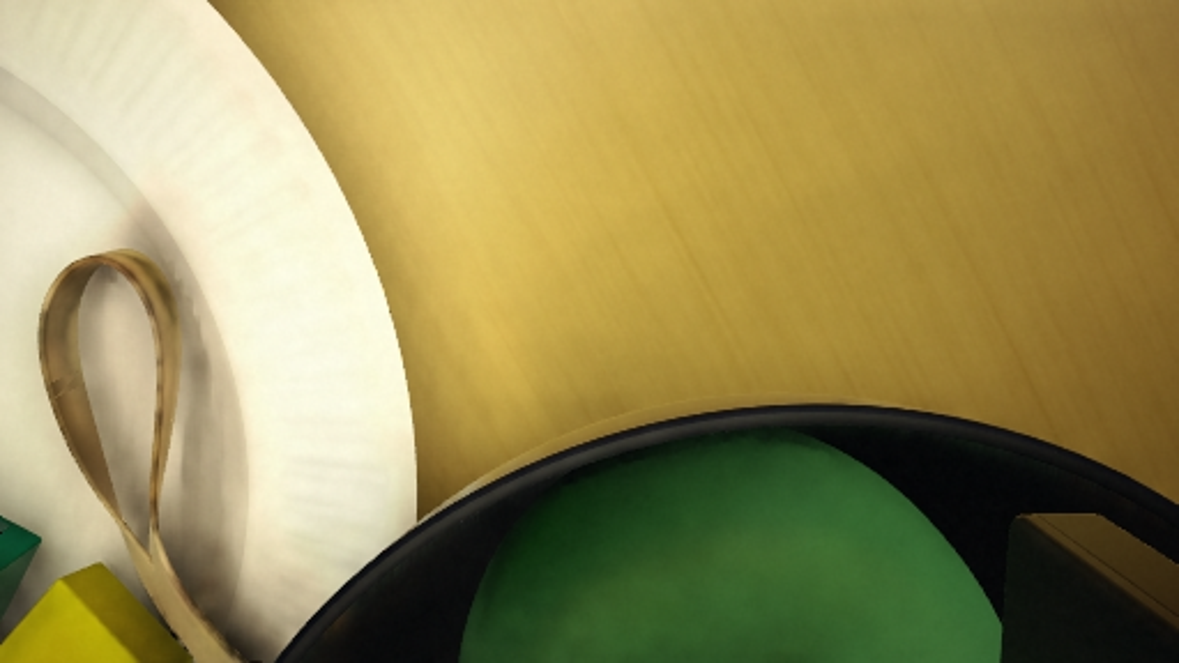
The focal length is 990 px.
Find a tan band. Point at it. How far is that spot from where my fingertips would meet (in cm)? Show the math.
Where the fingertips would meet: at (509, 571), depth ~ 9.6 cm
Tan band: at (56, 385), depth ~ 17.6 cm
Forward = object depth - fingertip depth = 17.6 - 9.6 = 8.0 cm
Right of the fingertips ~ -8.7 cm
Down from the fingertips ~ -1.4 cm
Distance = sqrt(forward**2 + right**2 + down**2) = sqrt(8.0**2 + (-8.7)**2 + (-1.4)**2) = 11.9 cm
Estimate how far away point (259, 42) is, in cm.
17.7
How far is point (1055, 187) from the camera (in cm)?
18.2
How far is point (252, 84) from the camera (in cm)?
15.7
